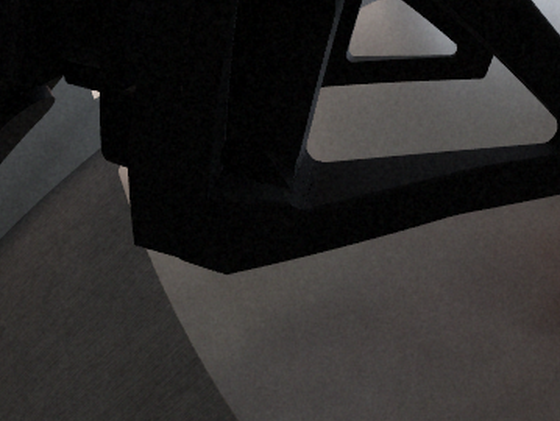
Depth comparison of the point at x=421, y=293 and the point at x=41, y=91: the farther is the point at x=421, y=293.
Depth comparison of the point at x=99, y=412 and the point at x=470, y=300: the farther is the point at x=99, y=412.
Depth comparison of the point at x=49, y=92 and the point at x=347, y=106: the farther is the point at x=347, y=106.
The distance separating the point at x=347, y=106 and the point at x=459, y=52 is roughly 0.315 meters.
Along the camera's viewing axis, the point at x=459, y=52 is 0.126 meters out.
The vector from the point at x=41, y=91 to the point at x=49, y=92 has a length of 0.006 meters.
